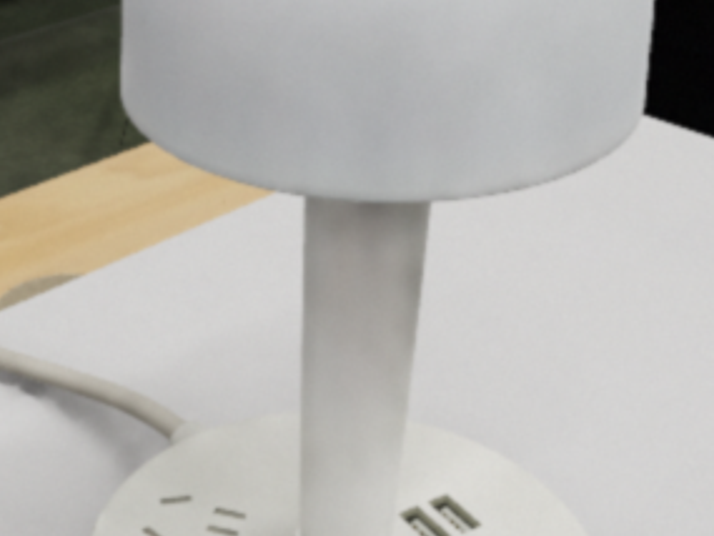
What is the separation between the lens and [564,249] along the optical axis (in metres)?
0.492

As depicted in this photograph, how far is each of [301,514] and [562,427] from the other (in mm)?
132

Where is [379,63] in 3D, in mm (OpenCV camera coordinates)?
(3, -28, 195)

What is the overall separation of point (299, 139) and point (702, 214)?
34.6cm

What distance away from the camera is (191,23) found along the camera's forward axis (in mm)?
203

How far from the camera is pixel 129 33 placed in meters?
0.221

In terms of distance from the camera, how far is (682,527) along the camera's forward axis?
1.195ft

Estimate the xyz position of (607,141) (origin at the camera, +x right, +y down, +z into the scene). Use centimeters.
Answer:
(3.8, -1.9, 21.8)

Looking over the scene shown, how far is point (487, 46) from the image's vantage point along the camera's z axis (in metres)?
0.197

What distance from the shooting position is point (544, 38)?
200mm

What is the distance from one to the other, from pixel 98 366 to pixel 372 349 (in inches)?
6.82

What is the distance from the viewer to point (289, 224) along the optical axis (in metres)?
0.496

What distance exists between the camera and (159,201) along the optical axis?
0.554 m

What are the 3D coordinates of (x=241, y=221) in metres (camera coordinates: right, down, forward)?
(-0.042, -0.017, 0.496)

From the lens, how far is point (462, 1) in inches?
7.63
